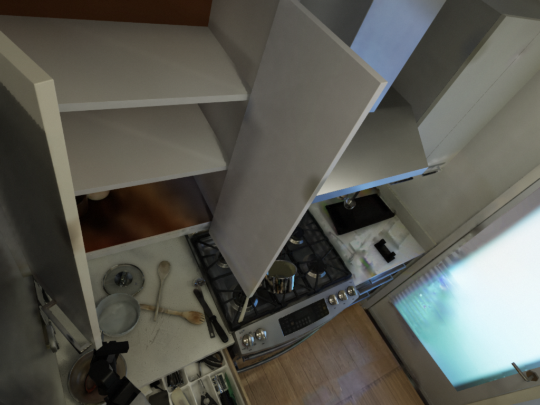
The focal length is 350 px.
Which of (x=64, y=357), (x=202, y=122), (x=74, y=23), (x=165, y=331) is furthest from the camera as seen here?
(x=165, y=331)

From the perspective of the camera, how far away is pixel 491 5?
118.7 cm

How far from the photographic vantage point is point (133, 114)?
1.071 m

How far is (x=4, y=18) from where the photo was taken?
2.502 ft

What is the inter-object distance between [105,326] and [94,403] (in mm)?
305

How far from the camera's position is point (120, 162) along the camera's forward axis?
943mm

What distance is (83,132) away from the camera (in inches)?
38.18

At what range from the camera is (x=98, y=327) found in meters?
0.858

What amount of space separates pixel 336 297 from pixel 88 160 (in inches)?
54.30

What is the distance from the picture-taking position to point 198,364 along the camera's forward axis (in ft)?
5.326

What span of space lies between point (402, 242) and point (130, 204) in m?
1.772

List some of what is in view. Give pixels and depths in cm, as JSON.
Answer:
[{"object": "black rectangular slab", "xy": [363, 217], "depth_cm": 232.8}, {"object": "open cabinet door", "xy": [304, 56], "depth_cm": 67.8}, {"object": "glass lid", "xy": [131, 277], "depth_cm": 159.4}, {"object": "open drawer", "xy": [240, 389], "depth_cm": 155.1}, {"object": "black handled knife", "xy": [203, 303], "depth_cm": 164.2}, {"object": "bowl", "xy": [123, 311], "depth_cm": 151.4}]

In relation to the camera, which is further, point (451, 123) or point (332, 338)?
point (332, 338)

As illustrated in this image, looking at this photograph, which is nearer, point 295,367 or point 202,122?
point 202,122

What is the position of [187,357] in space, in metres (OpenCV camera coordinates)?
(-0.353, 0.661, 1.487)

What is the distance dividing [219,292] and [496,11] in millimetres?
1562

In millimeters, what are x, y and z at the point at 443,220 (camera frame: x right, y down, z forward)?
(1090, 114, 2184)

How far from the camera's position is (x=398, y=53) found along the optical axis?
3.645ft
